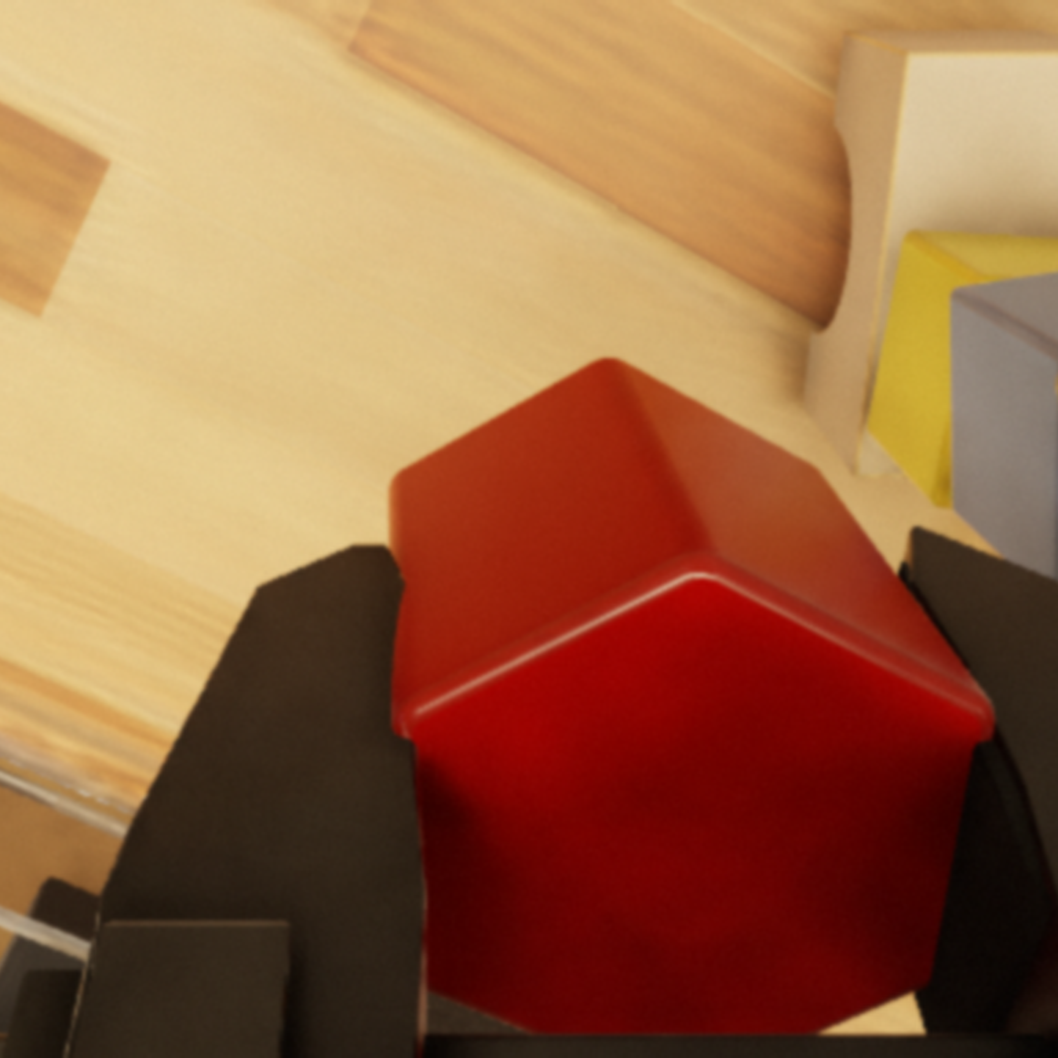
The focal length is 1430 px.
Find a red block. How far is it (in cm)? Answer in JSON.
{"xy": [624, 753], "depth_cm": 8.9}
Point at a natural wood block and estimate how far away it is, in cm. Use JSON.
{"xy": [962, 117], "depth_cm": 18.7}
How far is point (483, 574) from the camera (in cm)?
9.7
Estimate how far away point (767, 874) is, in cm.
9.3
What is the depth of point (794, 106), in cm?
21.5
